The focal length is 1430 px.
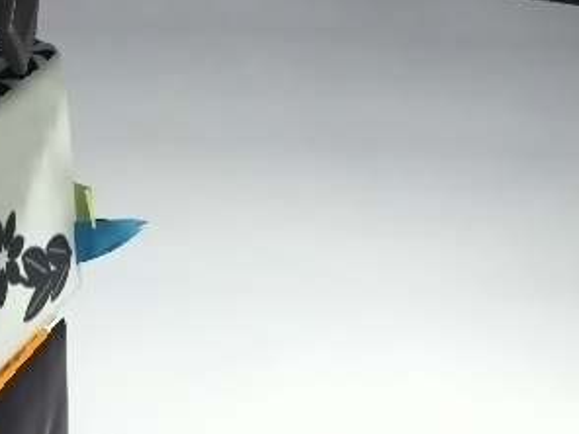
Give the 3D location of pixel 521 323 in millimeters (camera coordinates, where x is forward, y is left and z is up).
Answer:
(619, -98, -46)

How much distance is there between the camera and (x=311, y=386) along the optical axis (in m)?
0.558

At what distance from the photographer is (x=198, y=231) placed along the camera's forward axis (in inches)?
26.66

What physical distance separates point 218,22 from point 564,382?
0.473 meters

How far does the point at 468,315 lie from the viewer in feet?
2.040

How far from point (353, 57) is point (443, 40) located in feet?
0.257

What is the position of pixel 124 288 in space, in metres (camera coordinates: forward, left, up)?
(0.619, 0.072, -0.031)

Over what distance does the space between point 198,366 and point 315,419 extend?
0.185 ft

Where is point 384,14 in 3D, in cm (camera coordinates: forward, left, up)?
(101.8, -6.5, 14.1)

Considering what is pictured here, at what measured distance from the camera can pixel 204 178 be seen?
73.4 centimetres

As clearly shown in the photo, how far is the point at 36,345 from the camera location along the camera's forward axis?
41.8 cm

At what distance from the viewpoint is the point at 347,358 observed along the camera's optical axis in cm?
58.0

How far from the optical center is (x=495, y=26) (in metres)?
1.009

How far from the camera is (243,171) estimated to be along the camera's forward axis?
74.7 cm

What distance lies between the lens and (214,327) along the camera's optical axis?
59.4 cm

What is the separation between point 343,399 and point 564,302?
13.8cm
